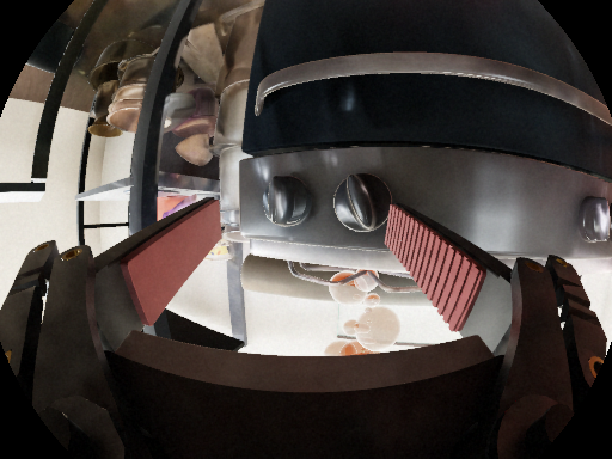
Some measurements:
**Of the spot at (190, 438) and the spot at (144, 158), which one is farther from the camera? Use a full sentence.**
Of the two, the spot at (144, 158) and the spot at (190, 438), the farther is the spot at (144, 158).

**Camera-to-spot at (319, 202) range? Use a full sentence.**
From the lens, the spot at (319, 202) is about 0.196 m away.

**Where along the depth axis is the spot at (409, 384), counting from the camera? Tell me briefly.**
The depth of the spot at (409, 384) is 0.019 m.

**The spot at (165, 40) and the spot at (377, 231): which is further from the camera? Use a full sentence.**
Comparing the spot at (377, 231) and the spot at (165, 40), the more distant object is the spot at (165, 40).

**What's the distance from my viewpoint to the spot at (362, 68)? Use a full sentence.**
From the viewpoint of this photo, the spot at (362, 68) is 0.135 m away.

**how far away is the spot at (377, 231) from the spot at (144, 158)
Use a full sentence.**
Measured in 3D, the distance from the spot at (144, 158) to the spot at (377, 231) is 0.570 m.

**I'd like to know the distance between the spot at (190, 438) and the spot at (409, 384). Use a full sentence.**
Measured point to point, the spot at (190, 438) and the spot at (409, 384) are 0.023 m apart.

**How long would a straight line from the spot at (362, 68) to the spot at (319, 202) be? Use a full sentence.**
From the spot at (362, 68) to the spot at (319, 202) it is 0.119 m.

